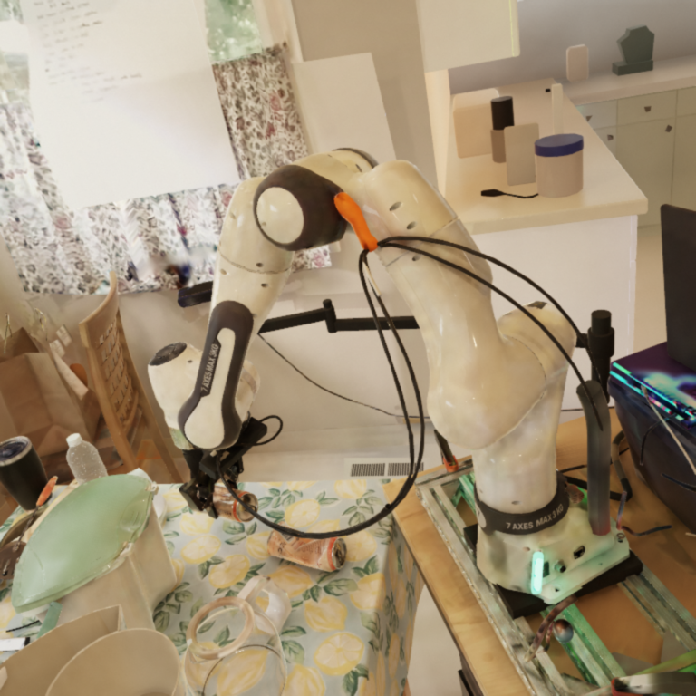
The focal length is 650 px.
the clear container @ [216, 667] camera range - 91.1 centimeters.
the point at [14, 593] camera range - 98.5 centimeters.
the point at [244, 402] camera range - 102.7 centimeters.
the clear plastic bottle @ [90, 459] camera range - 137.6 centimeters.
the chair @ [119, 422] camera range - 214.0 centimeters.
